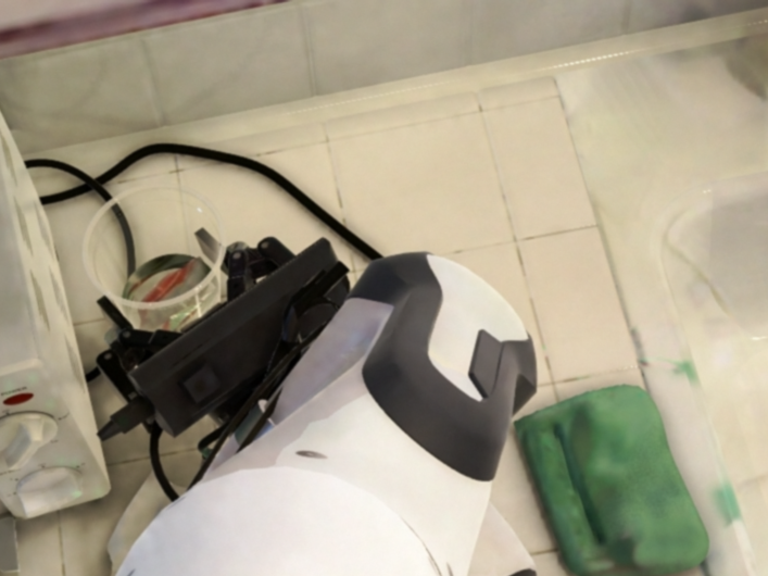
### What's the biggest dimension of the green cloth, in centimetres? Round it. Just the number.
12

### What width must the gripper clear to close on the green cloth, in centimetres? Round it. Just the number.
9

